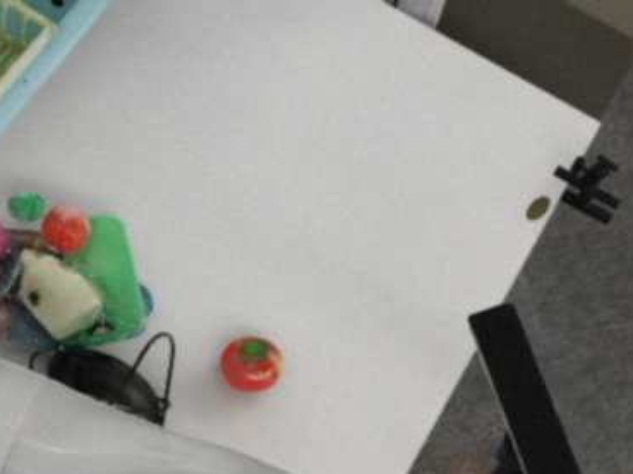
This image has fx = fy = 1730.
[INFO] the red toy tomato distance from lens: 5.5 feet
[INFO] the red toy tomato grasp width: 0.2 feet
